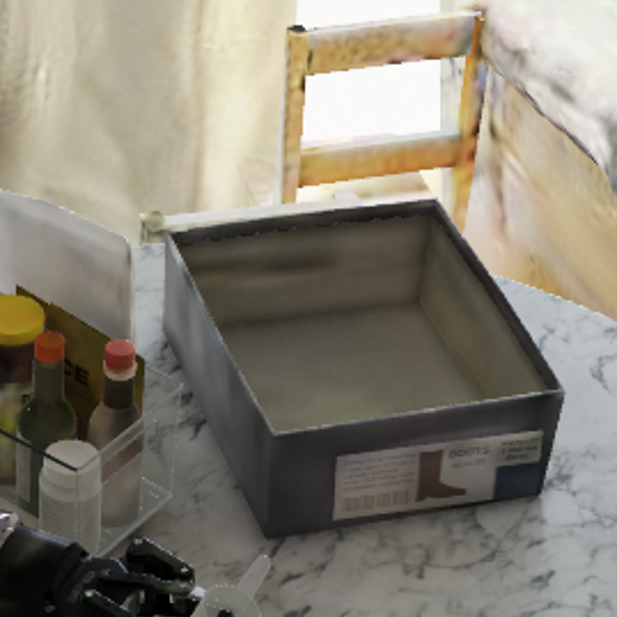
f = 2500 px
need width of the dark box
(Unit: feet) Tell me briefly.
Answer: Edge to edge, the dark box spans 1.0 feet.
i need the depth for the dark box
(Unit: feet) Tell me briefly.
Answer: The dark box lies at roughly 7.7 feet from the camera.
